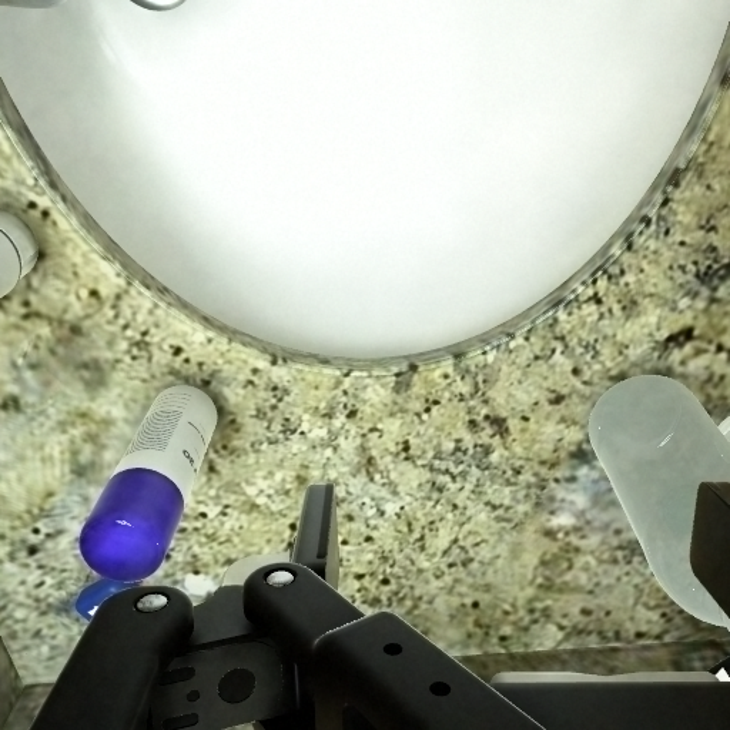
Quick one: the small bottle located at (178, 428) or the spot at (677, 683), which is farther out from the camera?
small bottle located at (178, 428)

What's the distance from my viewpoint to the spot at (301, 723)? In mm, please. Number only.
114

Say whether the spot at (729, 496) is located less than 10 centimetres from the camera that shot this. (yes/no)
No.

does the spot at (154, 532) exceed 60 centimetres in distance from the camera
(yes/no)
No.

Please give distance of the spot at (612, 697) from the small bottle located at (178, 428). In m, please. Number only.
0.293

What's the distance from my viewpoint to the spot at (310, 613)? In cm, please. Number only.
10.3

